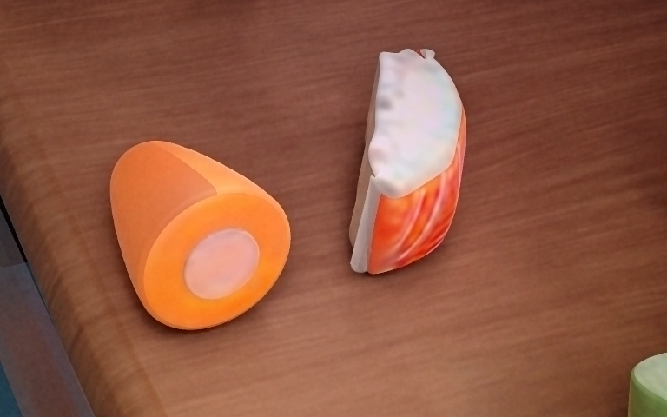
Can you tell me which is farther away, pixel (x=570, y=149) or pixel (x=636, y=387)? Answer in JSON.
Answer:
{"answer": "pixel (x=570, y=149)"}
Estimate the distance between the camera and pixel (x=151, y=310). Report lengths in mm. Answer in JSON.
Answer:
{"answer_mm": 333}
Is pixel (x=551, y=177) nearer to the camera than pixel (x=224, y=204), or the other way round? Answer in JSON.
Answer:
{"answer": "pixel (x=224, y=204)"}
Along the viewing direction, how far away is pixel (x=286, y=291)? Report lengths in mm. Answer in JSON.
Answer:
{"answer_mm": 358}
Estimate depth: pixel (x=32, y=175). Report lengths in mm. Answer in JSON.
Answer:
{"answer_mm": 374}
Tell me the distance between pixel (x=224, y=204) and pixel (x=151, y=310). Report lengths in mm. Answer in JSON.
Answer:
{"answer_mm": 28}
